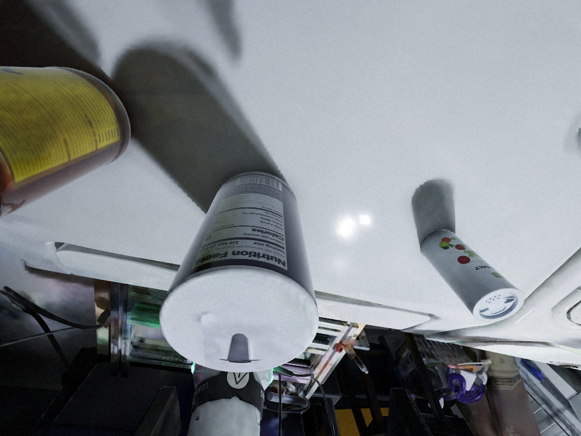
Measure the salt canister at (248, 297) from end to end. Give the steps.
Actual size ≈ 13.3 cm
Edges: (213, 368), (297, 201)
Size in the image = √((297 − 213)² + (368 − 201)²) = 187 px
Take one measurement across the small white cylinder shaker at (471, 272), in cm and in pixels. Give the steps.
Actual size ≈ 4.1 cm
Edges: (455, 293), (483, 260)
Size in the image = √((483 − 455)² + (293 − 260)²) = 43 px
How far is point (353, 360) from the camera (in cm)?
165.0
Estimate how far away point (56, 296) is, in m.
1.473
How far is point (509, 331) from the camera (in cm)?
37.9
